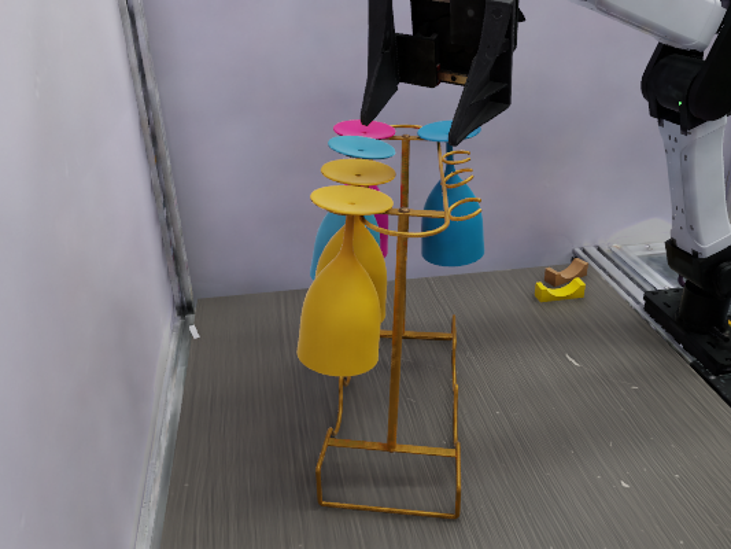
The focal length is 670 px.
Can you tell how far the point at x=514, y=324 is from the camera?
1) 149.3 centimetres
2) 73.3 centimetres
3) 51.4 centimetres
4) 104.6 centimetres
4
camera to the yellow wine glass at x=349, y=306 distance pls
1) 126.6 centimetres
2) 61.7 centimetres
2
Going by depth from the camera, is the yellow block at x=572, y=291 the nearer one relative to the gold wine glass rack at x=456, y=452?
1) Yes
2) No
2
